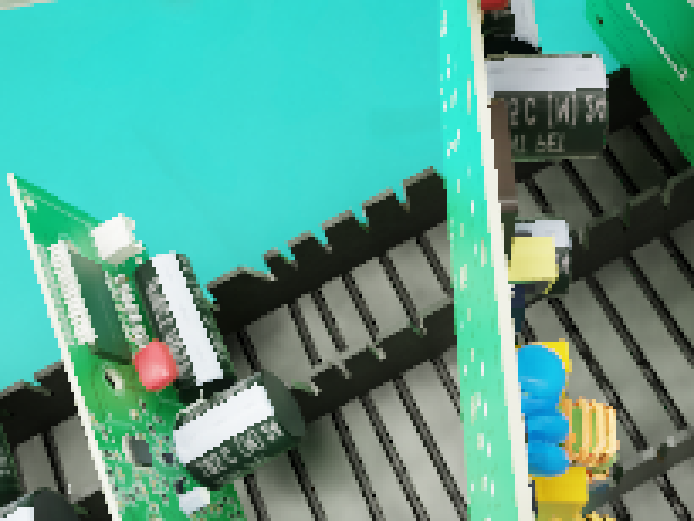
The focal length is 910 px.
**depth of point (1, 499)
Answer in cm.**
24.7 cm.

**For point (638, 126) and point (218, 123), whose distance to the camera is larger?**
Point (218, 123).

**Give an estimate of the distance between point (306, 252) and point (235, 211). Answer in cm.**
5.7 cm.

